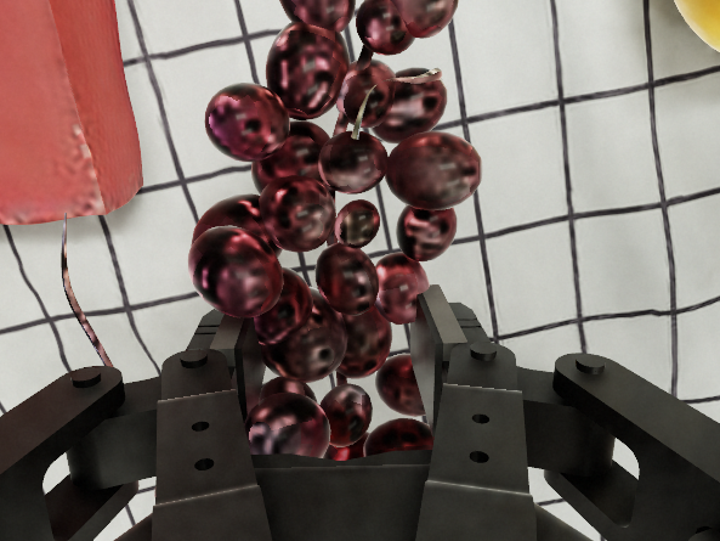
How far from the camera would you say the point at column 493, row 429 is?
0.085 m
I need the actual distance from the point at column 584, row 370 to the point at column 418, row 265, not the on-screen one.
0.053 m
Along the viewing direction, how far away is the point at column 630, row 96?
0.242 m
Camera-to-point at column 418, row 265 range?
0.153 m
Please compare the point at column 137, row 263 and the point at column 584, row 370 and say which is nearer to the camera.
the point at column 584, row 370
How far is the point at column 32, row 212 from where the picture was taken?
0.201 m
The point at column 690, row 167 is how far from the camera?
0.255 m
